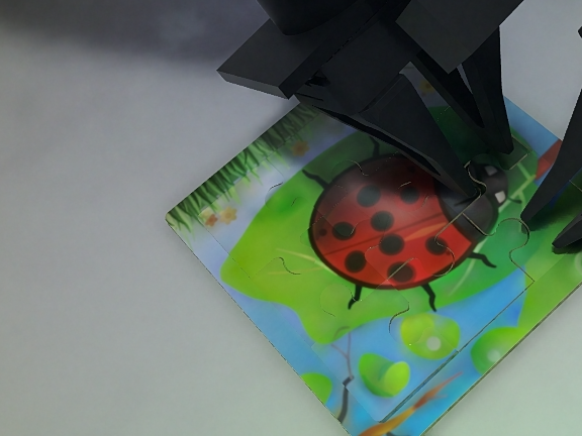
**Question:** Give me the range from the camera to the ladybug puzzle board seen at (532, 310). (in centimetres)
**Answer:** 36cm

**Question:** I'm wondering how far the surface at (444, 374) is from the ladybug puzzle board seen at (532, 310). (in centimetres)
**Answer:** 4cm

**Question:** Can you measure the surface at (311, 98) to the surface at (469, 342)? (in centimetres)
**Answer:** 11cm

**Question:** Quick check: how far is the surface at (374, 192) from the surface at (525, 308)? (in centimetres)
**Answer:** 8cm

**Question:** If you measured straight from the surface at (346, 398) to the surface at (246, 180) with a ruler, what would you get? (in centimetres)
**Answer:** 11cm

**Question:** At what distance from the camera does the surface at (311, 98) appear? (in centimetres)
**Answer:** 36cm

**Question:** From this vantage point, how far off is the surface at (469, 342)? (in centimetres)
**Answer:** 36cm

